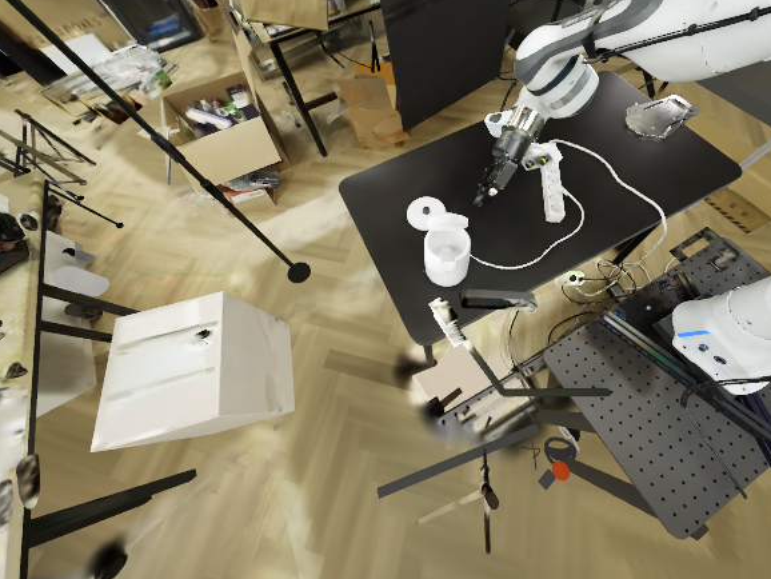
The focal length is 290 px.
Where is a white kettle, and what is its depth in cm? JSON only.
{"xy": [447, 254], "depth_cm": 90.7}
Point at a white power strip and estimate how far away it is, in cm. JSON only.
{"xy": [550, 200], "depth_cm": 95.1}
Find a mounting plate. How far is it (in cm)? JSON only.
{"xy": [647, 127], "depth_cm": 108.8}
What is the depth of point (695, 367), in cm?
68.4
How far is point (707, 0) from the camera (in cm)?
34.2
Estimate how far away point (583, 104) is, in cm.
58.0
